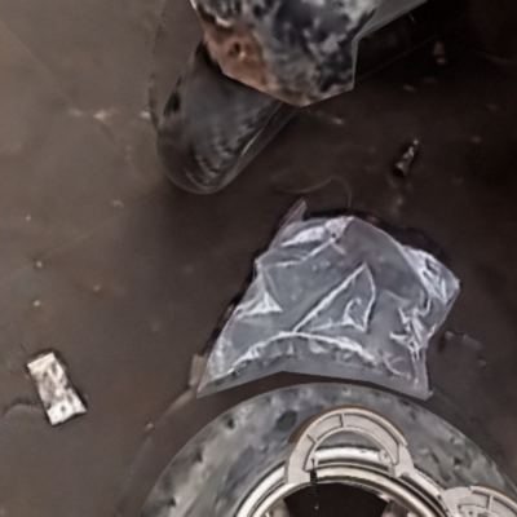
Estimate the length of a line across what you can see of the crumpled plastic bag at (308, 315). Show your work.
Actual size ≈ 22.4 cm
Endpoints: (243, 296), (425, 349)
Apparent size = √((425 - 243)² + (349 - 296)²) = 190 px
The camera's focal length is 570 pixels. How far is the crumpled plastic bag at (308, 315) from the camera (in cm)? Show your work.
Depth = focal length × actual size / apparent size = 570 × 22.4 / 190 = 67.2 cm
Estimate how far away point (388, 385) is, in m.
0.666
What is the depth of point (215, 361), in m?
0.629
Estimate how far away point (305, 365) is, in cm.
64.6
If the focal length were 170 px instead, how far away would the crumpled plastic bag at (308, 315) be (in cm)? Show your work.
Depth = focal length × actual size / apparent size = 170 × 22.4 / 190 = 20.0 cm
